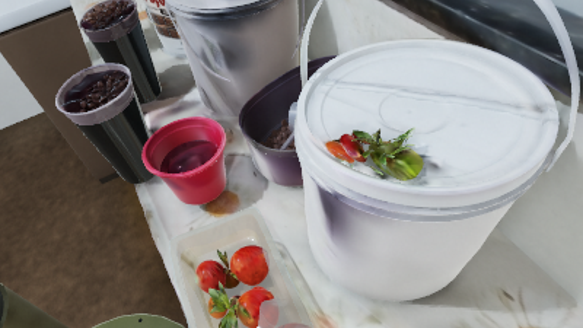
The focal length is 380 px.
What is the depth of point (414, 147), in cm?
27.2
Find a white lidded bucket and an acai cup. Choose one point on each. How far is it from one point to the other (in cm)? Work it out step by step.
White lidded bucket: pixel (231, 77), depth ≈ 54.2 cm
Acai cup: pixel (114, 115), depth ≈ 44.1 cm
Gap across the image ≈ 14.9 cm
Depth gap = 54.2 − 44.1 = 10.1 cm
Distance = √(gap across the image² + depth gap²) = √(14.9² + 10.1²) = 18.0 cm
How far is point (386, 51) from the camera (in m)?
0.35
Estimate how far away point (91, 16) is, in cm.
57.0
